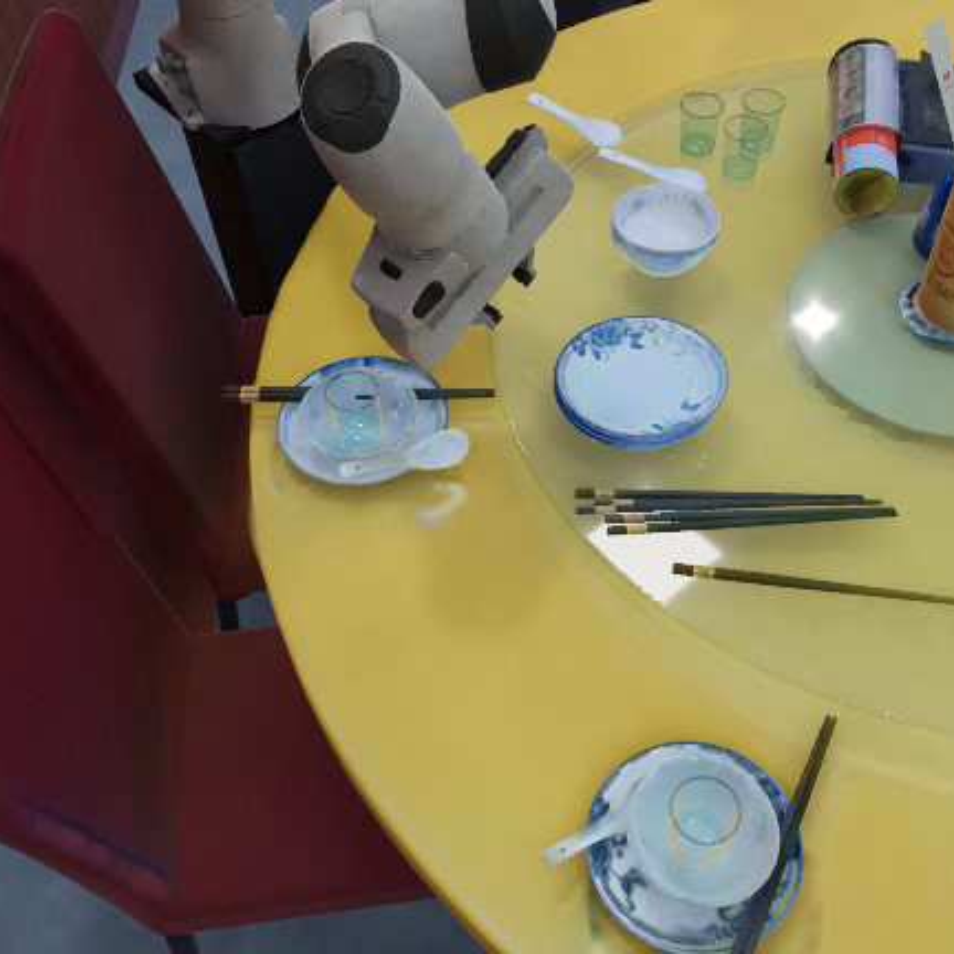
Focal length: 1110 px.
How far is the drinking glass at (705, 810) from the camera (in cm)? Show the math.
Actual size ≈ 7.2 cm
Edge pixels: (705, 775), (705, 869)
Apparent size = 869 - 775 = 94 px
Distance from the camera = focal length × actual size / apparent size = 1110 × 7.2 / 94 = 85.0 cm
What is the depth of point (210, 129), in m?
1.395
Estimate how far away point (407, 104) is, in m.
0.697
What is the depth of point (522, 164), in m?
0.857
